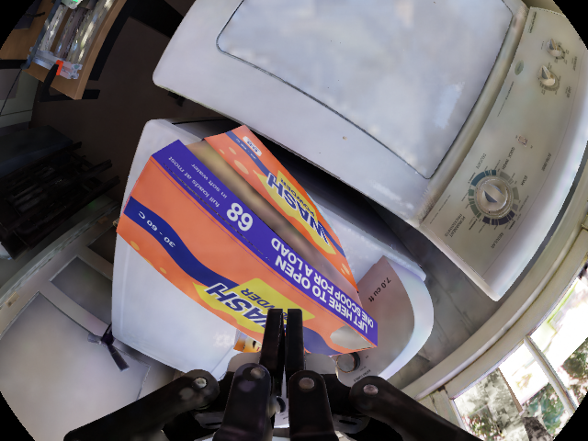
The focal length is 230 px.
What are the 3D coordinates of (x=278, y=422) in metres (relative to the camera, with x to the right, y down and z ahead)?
(-0.045, 0.600, 0.515)

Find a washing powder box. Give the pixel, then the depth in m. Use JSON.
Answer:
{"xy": [242, 211], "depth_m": 0.141}

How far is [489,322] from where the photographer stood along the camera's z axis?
0.379 metres

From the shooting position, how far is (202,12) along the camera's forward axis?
0.248 metres

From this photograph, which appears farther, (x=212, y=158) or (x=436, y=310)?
(x=436, y=310)

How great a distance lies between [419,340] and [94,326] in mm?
1122

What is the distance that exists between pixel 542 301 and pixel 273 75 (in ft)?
2.361

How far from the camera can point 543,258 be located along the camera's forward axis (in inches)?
12.04

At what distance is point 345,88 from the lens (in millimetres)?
311

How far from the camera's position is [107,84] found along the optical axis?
37.99 inches

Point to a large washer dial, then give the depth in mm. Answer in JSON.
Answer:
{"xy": [491, 203], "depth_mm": 281}

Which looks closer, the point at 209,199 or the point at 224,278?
the point at 209,199

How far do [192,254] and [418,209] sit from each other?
1.285 ft

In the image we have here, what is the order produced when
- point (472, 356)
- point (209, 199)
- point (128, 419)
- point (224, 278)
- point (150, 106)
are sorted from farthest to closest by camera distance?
point (150, 106) → point (472, 356) → point (224, 278) → point (209, 199) → point (128, 419)

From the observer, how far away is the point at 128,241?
0.530 feet

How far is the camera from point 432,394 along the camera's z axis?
430 millimetres

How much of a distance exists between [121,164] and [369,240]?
1524 mm

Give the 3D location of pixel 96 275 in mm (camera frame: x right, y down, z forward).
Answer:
(-977, 270, 844)

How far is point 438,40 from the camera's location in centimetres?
26.2
